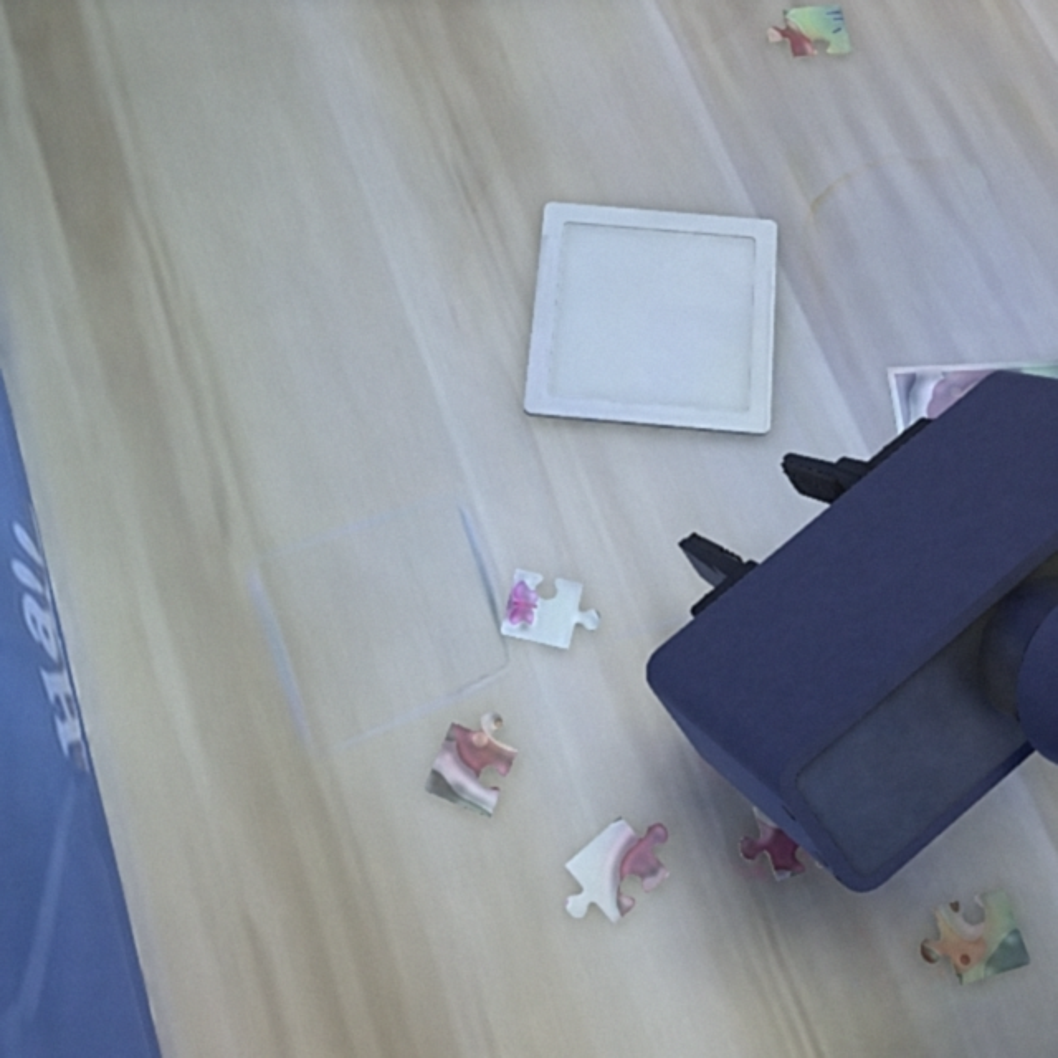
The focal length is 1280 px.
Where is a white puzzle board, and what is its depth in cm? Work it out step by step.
Position in the image: (624, 278)
Endpoints: (534, 308), (773, 328)
Size in the image = √((773 - 534)² + (328 - 308)²) = 240 px
True size ≈ 11.0 cm
Depth = focal length × true size / size in the image = 1280 × 11.0 / 240 = 58.7 cm
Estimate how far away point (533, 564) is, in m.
0.55
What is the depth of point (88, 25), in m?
0.64
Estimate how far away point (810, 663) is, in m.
0.33
